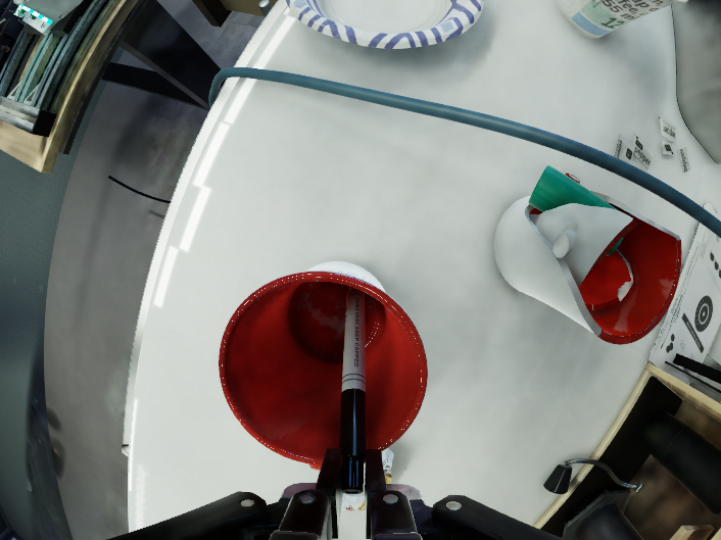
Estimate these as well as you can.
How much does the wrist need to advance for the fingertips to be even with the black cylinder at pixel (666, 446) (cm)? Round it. 8 cm
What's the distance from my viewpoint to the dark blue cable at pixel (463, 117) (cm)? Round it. 15 cm
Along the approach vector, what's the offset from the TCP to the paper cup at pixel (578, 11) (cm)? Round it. 3 cm
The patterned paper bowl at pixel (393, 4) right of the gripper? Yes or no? Yes
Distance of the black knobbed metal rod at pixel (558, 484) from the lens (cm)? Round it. 26 cm
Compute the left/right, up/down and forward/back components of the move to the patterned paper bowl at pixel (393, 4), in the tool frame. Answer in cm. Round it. 3 cm right / 31 cm up / 5 cm forward
